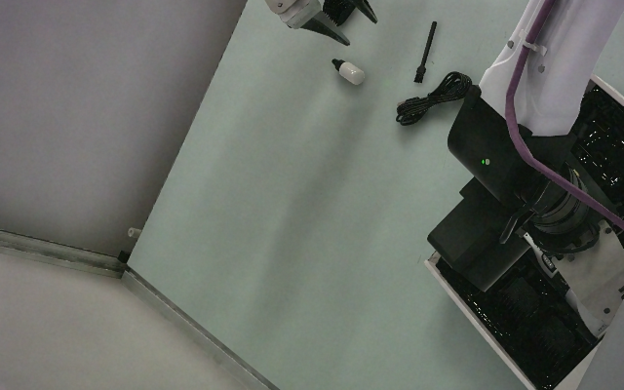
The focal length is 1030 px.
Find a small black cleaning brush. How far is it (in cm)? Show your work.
Position in the image: (420, 74)
Opposite edges: (417, 82), (436, 23)
Span in pixels = √((436 - 417)² + (82 - 23)²) = 62 px
Actual span ≈ 7.9 cm
Distance = focal length × actual span / span in pixels = 1030 × 7.9 / 62 = 131.2 cm
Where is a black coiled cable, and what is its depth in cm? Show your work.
Position in the image: (420, 106)
Opposite edges: (396, 116), (470, 78)
Span in pixels = √((470 - 396)² + (116 - 78)²) = 83 px
Actual span ≈ 10.2 cm
Distance = focal length × actual span / span in pixels = 1030 × 10.2 / 83 = 126.6 cm
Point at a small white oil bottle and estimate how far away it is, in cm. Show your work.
Position in the image: (356, 79)
Opposite edges: (341, 66), (362, 80)
Span in pixels = √((362 - 341)² + (80 - 66)²) = 25 px
Actual span ≈ 3.4 cm
Distance = focal length × actual span / span in pixels = 1030 × 3.4 / 25 = 140.1 cm
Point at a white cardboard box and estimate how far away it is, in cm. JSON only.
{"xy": [501, 351], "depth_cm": 105.2}
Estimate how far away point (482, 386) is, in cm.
112.8
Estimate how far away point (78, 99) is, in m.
1.47
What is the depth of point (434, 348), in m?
1.18
